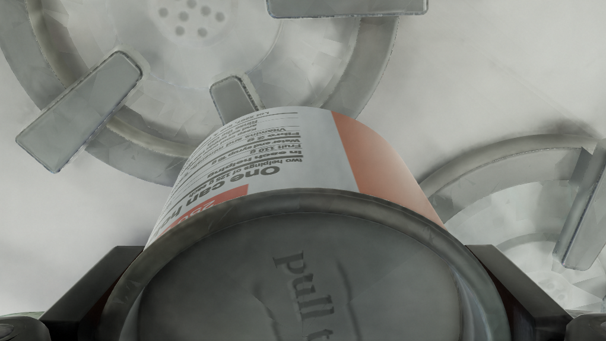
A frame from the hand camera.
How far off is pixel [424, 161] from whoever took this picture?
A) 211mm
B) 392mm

A

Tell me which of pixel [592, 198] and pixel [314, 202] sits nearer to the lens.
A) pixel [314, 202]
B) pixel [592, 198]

A

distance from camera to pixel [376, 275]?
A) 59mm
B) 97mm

B

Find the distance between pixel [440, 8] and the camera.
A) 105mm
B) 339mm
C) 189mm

C

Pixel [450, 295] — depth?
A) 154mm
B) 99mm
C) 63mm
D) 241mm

B

